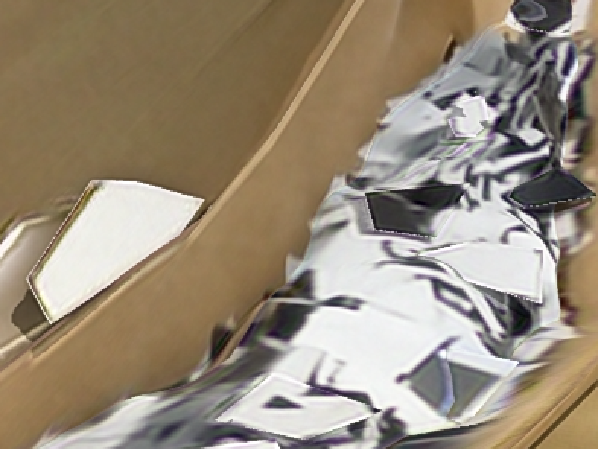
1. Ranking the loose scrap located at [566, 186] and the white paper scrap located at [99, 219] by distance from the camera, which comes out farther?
The loose scrap.
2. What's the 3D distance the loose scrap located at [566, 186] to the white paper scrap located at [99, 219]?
0.226 m.
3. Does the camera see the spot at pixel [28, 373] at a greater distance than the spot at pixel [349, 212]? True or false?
False.
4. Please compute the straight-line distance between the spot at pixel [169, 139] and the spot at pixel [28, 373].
0.101 m.
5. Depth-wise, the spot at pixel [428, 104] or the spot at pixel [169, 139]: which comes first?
The spot at pixel [169, 139].
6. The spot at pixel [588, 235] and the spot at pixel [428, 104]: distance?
0.092 m.
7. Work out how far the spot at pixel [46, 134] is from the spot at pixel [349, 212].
0.144 m.
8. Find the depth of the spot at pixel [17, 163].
0.799 m.
